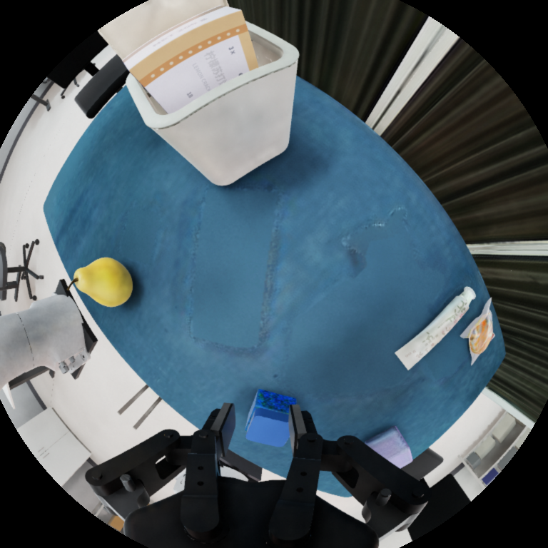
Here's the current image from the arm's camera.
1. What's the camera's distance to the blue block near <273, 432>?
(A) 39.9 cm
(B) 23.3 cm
B
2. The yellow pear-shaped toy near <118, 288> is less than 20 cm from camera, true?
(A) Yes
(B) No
B
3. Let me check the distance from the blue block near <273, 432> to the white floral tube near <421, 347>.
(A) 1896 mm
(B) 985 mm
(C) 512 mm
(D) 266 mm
D
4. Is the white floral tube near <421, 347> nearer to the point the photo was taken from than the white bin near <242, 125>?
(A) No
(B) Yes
A
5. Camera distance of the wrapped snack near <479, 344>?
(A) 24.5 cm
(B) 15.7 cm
A
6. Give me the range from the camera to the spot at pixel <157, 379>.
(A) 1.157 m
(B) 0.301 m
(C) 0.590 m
B
